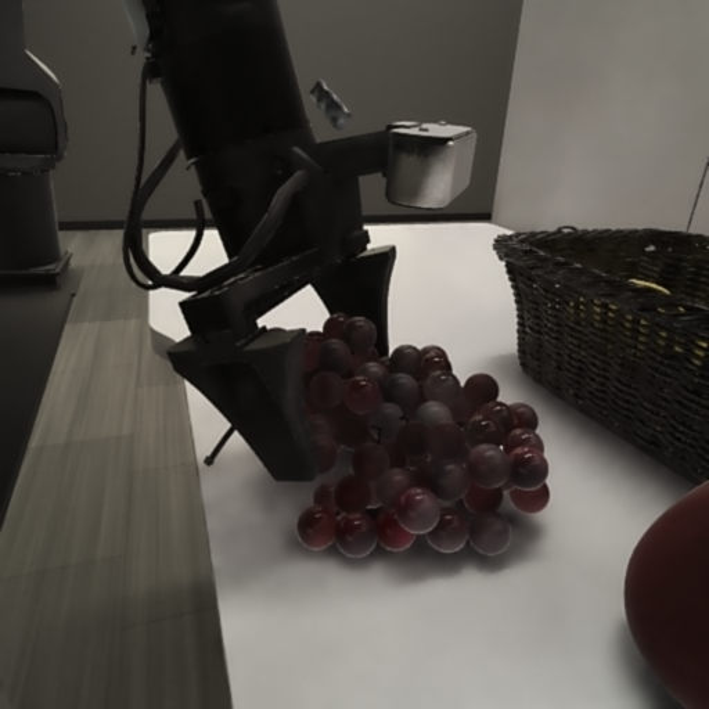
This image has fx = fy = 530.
The distance between the lens and the black basket at pixel (652,411) is 11.8 inches.
Of the point at (370,654) and the point at (461,374), the camera is farther from the point at (461,374).
A straight line from the point at (216,119) to the black basket at pixel (652,411) would be 10.7 inches long.
The point at (544,694) appears at a camera distance of 7.2 inches.
The distance between the lens and the point at (327,514) is 9.2 inches.
distance from the point at (461,374) to the point at (519,108) is roughly 26.2 inches
Judging by eye, the point at (519,108) is 34.6 inches from the camera.
